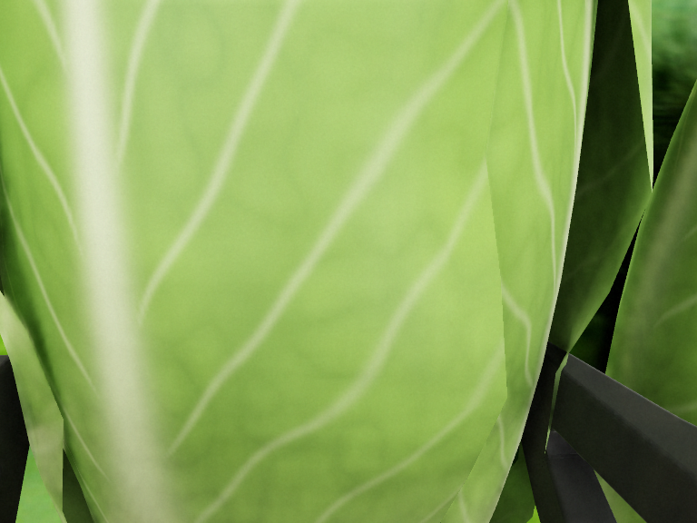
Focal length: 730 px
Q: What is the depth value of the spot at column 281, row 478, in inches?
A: 3.1 in
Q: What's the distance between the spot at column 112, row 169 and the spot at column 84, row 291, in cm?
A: 1.5 cm
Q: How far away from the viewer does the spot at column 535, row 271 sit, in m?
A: 0.084 m
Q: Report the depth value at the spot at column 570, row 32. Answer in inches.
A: 3.0 in
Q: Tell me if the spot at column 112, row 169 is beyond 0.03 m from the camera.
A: Yes
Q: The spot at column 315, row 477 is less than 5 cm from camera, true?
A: No
